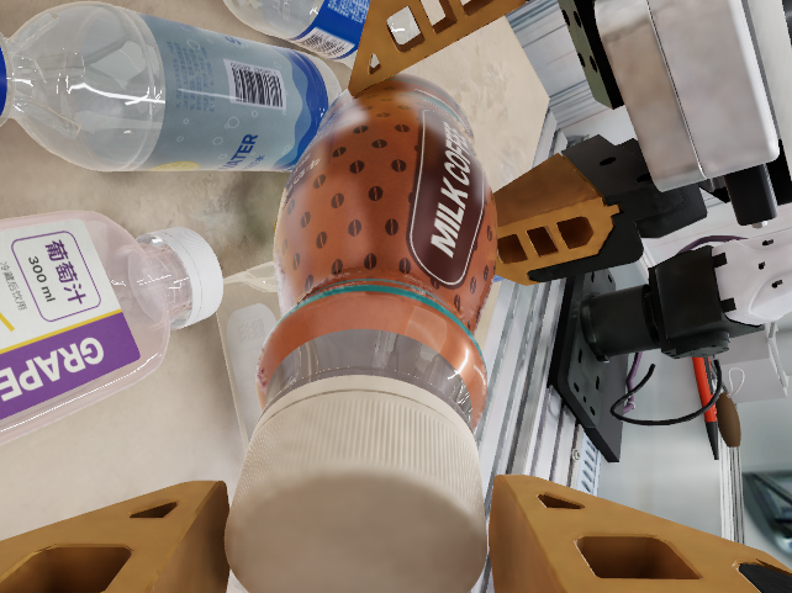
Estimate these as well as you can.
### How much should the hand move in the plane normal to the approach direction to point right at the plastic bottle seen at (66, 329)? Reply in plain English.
The sideways and vertical offset from the gripper's axis to the plastic bottle seen at (66, 329) is 9.7cm to the left and 2.5cm down.

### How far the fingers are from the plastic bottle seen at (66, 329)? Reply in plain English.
The distance from the fingertips to the plastic bottle seen at (66, 329) is 14.8cm.

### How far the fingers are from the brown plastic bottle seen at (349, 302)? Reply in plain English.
The distance from the fingertips to the brown plastic bottle seen at (349, 302) is 3.2cm.

